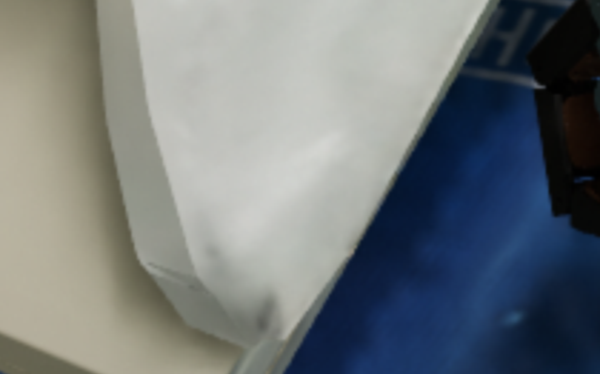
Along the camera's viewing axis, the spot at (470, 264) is 1.140 m out.
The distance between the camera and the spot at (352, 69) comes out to 0.776 m.
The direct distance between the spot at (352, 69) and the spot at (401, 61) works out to 0.013 m.
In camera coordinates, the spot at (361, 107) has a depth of 0.774 m.
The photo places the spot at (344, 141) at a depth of 0.770 m.
